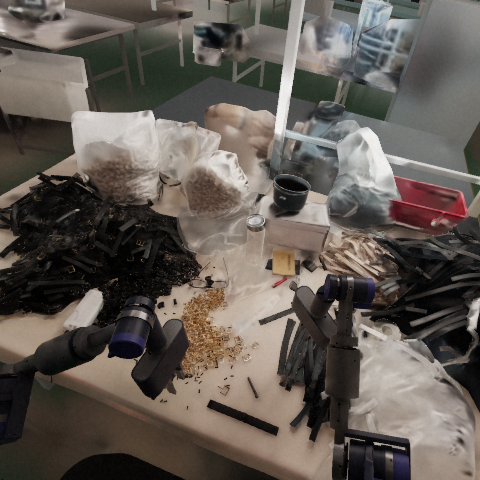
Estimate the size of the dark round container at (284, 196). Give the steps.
Actual size ≈ 14.0 cm
Edges: (274, 187), (306, 198)
Apparent size = √((306 − 274)² + (198 − 187)²) = 34 px
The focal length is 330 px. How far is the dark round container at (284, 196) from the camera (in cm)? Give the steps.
Depth = focal length × actual size / apparent size = 330 × 14.0 / 34 = 135.9 cm
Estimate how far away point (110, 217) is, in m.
1.213
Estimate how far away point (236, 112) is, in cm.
164.3
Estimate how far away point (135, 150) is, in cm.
126.3
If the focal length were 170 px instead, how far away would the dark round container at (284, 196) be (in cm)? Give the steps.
Depth = focal length × actual size / apparent size = 170 × 14.0 / 34 = 70.0 cm
